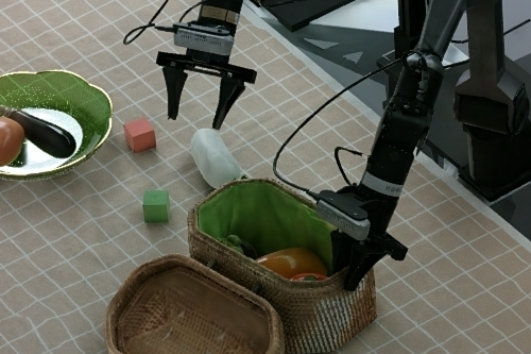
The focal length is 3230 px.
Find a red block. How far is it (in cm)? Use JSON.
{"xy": [135, 131], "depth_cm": 476.8}
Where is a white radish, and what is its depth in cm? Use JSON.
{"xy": [210, 159], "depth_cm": 467.4}
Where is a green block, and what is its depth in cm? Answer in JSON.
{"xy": [153, 213], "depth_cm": 464.9}
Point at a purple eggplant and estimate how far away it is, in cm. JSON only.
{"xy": [38, 135], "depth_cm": 477.4}
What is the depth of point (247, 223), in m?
4.549
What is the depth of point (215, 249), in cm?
442.0
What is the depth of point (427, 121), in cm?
428.8
